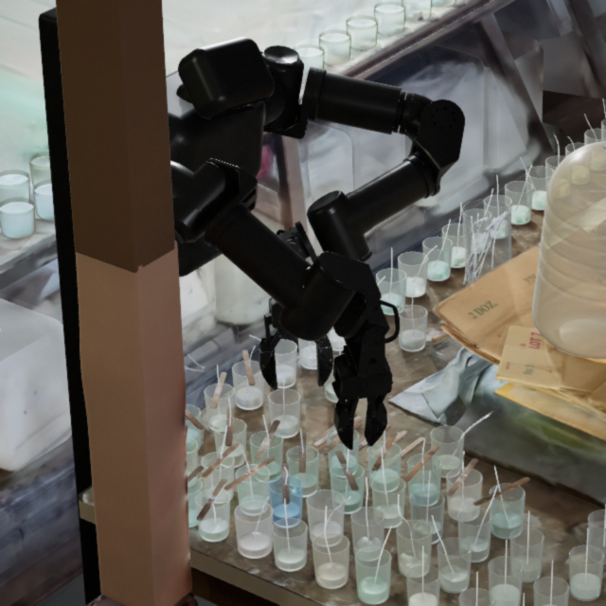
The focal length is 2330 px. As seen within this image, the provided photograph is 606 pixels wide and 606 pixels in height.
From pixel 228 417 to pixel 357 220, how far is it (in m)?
0.40

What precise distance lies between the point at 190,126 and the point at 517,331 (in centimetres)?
66.9

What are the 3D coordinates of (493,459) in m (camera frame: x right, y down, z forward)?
(0.321, 0.263, 3.918)

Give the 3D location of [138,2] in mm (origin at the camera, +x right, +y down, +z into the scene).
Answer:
(-225, -411, 3192)

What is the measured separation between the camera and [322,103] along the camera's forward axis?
409.0 cm

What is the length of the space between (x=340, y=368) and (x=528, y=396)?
19.61 inches

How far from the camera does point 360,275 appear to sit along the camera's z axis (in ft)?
11.31

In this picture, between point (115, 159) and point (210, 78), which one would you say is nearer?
point (115, 159)

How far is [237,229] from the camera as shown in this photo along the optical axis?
3467 mm

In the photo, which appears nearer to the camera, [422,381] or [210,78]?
[210,78]

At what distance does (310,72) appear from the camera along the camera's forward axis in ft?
13.44

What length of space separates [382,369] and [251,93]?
1.942ft

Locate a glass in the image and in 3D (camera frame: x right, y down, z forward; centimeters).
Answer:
(388, 25), at (20.9, -67.8, 568.5)

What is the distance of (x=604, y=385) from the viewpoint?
3876 mm

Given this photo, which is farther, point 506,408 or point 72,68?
point 506,408

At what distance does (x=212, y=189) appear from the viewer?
11.595 feet

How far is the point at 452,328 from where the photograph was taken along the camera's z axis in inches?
158.92

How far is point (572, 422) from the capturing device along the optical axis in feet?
12.68
